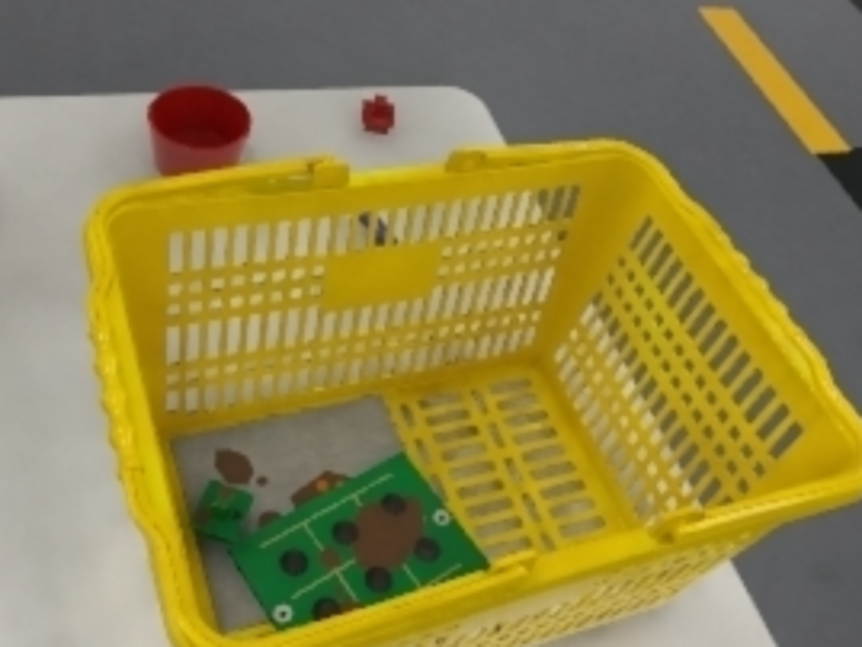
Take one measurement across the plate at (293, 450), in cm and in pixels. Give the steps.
True span ≈ 14.1 cm
Edges: (182, 494), (403, 445)
Span in pixels = √((403 - 182)² + (494 - 445)²) = 226 px
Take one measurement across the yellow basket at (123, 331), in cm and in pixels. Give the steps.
True span ≈ 27.1 cm
Edges: (400, 169), (553, 639)
Span in pixels = √((553 - 400)² + (639 - 169)²) = 494 px
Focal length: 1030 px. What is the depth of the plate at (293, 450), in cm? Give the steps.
Distance = focal length × true span / span in pixels = 1030 × 14.1 / 226 = 64.3 cm
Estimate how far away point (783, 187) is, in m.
2.119
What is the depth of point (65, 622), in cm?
54.9
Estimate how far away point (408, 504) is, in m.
0.628
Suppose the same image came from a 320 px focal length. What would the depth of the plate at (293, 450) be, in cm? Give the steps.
Distance = focal length × true span / span in pixels = 320 × 14.1 / 226 = 20.0 cm
